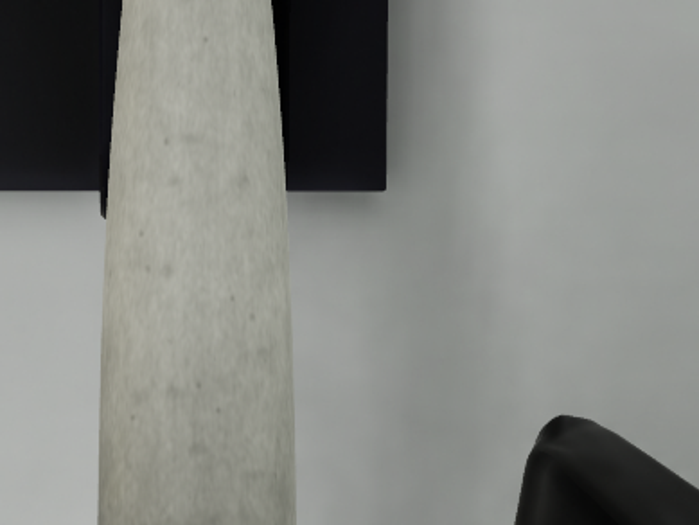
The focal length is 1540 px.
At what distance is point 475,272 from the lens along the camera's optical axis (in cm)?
29.0

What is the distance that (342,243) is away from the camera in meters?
0.29

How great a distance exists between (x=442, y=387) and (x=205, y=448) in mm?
159

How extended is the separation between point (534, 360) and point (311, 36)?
7.3 cm

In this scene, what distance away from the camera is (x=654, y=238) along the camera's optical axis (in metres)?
0.29

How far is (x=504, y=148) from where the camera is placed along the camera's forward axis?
0.29 metres

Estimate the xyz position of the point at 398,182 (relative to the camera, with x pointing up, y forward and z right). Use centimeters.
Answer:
(1.5, 28.7, 0.9)

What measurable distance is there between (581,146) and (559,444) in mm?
175

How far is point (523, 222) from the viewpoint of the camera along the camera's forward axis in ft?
0.95

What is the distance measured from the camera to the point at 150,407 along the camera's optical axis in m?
0.14

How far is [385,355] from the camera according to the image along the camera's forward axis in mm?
289

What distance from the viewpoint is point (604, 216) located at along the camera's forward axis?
0.29 m

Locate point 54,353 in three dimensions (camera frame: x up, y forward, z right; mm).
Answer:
(-17, 280, -54)

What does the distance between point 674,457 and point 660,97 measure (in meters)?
0.07

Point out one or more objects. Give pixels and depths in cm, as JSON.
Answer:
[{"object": "knife", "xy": [198, 200], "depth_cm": 13.6}]
